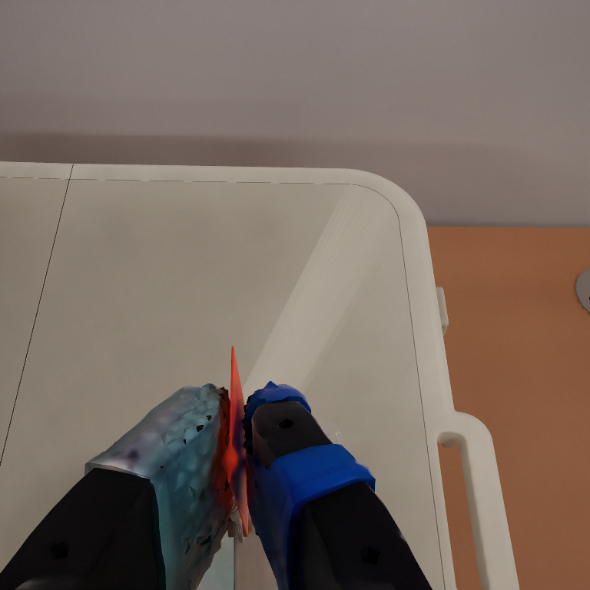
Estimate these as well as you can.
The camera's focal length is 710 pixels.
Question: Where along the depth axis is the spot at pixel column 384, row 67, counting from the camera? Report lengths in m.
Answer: About 0.677 metres from the camera.

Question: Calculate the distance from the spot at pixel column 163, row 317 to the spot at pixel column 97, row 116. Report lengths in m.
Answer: 0.332 metres

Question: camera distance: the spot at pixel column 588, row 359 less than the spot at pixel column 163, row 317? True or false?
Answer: false

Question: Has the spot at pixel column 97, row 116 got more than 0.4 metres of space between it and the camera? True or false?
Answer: true

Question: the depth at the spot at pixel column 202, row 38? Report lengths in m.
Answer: Looks like 0.647 metres.

